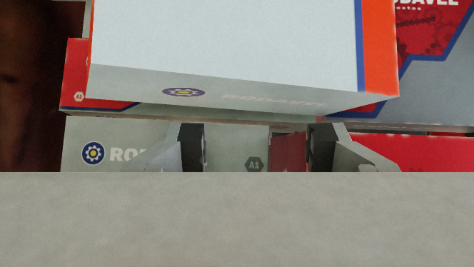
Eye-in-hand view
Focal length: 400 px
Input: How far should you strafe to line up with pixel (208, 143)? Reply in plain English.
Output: About 0.9 in to the left, I think.
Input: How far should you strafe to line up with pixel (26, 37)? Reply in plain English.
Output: About 4.7 in to the left, I think.
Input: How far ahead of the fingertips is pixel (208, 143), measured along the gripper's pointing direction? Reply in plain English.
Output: Close to 1.4 in.
